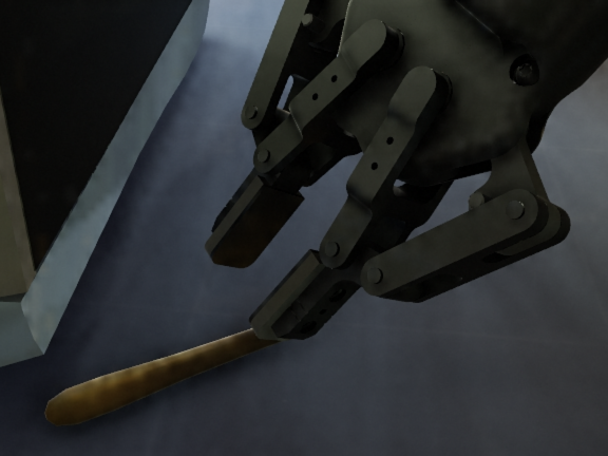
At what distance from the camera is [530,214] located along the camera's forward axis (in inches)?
7.80

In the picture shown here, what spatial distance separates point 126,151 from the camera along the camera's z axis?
350mm

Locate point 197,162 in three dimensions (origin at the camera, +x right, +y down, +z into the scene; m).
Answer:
(-0.061, -0.038, 0.427)

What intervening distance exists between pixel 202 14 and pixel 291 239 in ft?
0.872

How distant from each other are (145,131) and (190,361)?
151mm

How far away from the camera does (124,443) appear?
0.856 feet

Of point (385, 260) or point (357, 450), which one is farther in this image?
point (357, 450)

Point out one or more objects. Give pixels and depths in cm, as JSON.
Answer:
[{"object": "yellow brown stick", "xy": [108, 394], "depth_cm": 26.5}]

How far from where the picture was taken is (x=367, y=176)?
228mm

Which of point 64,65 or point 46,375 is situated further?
point 46,375

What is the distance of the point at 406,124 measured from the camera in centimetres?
22.1

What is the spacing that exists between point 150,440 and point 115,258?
4.39 inches

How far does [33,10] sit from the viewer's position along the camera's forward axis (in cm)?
22.6

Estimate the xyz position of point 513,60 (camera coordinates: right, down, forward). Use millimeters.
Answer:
(59, -47, 210)

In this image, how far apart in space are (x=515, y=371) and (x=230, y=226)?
127 mm

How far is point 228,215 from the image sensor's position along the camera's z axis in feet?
0.895

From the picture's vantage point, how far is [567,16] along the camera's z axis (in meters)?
0.196

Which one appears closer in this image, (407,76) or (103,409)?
(407,76)
